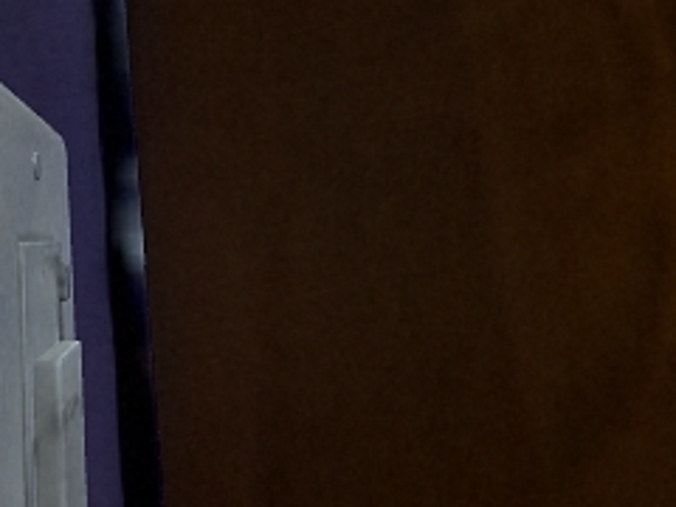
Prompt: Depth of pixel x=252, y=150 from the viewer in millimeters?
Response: 300 mm

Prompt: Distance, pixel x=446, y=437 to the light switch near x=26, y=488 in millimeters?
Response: 254 mm

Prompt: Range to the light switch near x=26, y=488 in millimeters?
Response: 92 mm

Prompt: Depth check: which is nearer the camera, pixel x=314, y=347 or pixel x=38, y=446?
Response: pixel x=38, y=446

